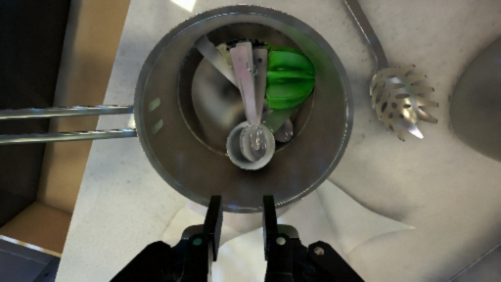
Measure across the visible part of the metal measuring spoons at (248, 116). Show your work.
Actual size: about 13.1 cm
Opposite edges: (248, 42), (248, 159)
Apparent size = 159 - 42 = 117 px
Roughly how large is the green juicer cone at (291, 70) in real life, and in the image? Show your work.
Actual size: about 5.7 cm
Opposite edges: (291, 48), (291, 106)
Apparent size = 106 - 48 = 58 px
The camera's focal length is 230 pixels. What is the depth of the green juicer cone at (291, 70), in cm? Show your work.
Distance from the camera = focal length * actual size / apparent size = 230 * 5.7 / 58 = 22.6 cm
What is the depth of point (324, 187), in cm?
33.4
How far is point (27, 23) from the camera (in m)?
0.334
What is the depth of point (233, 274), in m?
0.332
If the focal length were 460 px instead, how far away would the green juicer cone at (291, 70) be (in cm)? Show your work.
Distance from the camera = focal length * actual size / apparent size = 460 * 5.7 / 58 = 45.2 cm
